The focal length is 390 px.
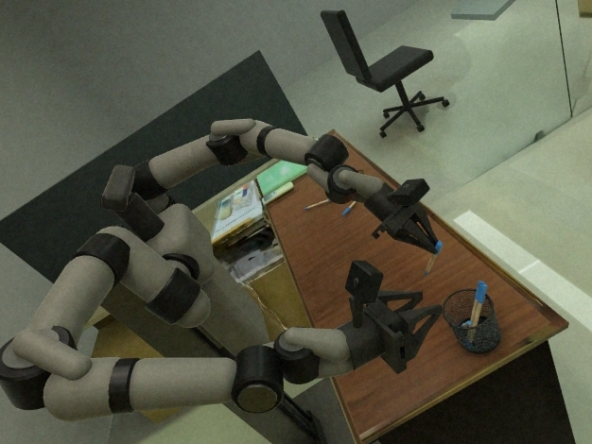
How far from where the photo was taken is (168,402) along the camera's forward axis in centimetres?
46.3

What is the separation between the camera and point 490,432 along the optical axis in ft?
2.992

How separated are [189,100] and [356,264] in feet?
4.883

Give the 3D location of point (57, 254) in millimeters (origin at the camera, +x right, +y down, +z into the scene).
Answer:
(-1170, 159, 1923)

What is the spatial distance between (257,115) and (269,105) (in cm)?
7.1

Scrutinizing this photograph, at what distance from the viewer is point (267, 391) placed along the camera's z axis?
18.19 inches

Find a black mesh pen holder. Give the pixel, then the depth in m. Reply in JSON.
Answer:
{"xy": [493, 340], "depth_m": 0.741}

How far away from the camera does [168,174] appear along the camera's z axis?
2.944 ft

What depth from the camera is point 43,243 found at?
188.0 cm

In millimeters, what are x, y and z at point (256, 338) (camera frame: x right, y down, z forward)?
(-97, 288, 967)

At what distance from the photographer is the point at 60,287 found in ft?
1.927

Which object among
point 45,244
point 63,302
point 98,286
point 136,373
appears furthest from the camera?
point 45,244

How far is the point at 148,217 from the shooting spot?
82.0 centimetres

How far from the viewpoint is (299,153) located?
2.378ft

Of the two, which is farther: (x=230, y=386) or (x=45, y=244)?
(x=45, y=244)

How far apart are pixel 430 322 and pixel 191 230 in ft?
1.733

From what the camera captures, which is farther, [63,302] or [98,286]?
[98,286]

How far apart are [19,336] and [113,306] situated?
393mm
